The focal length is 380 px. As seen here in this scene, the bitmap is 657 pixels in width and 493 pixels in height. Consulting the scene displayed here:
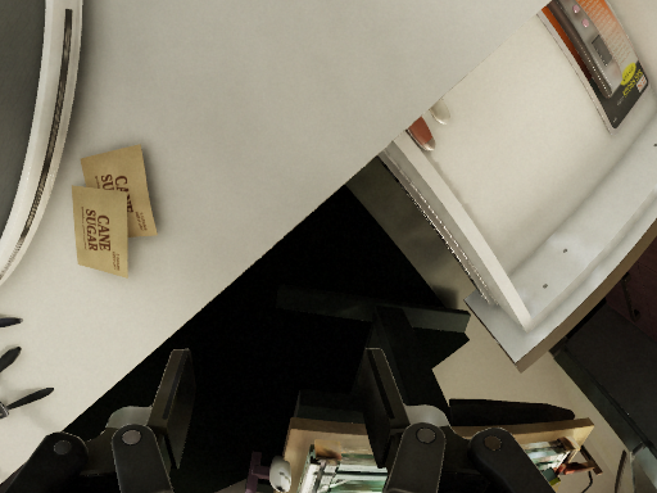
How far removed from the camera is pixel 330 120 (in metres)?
0.22

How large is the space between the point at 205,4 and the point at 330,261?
3.285ft

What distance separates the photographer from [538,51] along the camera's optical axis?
350mm

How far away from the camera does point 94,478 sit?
68mm

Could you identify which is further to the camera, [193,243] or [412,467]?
[193,243]

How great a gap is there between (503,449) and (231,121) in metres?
0.21

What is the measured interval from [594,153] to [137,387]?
1.56m

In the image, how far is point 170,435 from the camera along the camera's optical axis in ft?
0.29

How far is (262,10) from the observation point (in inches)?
7.59

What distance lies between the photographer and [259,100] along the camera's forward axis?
21.0 centimetres

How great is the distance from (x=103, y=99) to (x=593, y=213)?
0.51 meters

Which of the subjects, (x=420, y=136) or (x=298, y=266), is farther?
(x=298, y=266)

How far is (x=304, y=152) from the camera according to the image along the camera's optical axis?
22.2 cm

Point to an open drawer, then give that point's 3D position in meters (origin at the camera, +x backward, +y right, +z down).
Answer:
(519, 198), at (-0.402, 0.225, -0.055)

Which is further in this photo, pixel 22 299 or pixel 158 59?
pixel 22 299

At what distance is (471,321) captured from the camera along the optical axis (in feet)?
4.22

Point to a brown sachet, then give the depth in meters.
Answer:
(104,167), 0.210 meters

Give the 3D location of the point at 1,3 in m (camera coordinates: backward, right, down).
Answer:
(-0.146, -0.216, -0.171)

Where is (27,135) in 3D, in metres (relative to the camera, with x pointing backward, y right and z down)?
(-0.180, -0.193, -0.074)
